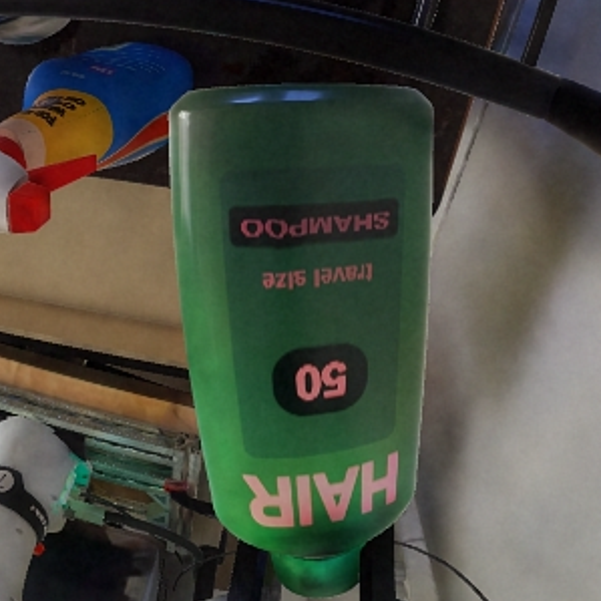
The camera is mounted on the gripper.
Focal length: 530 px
the surface at x=310, y=344 distance from viewpoint - 3 inches
the surface at x=304, y=324 depth value - 3 inches
estimated depth of the small green bottle seen at x=276, y=346 - 3 inches
the surface at x=451, y=47 observed depth - 5 inches
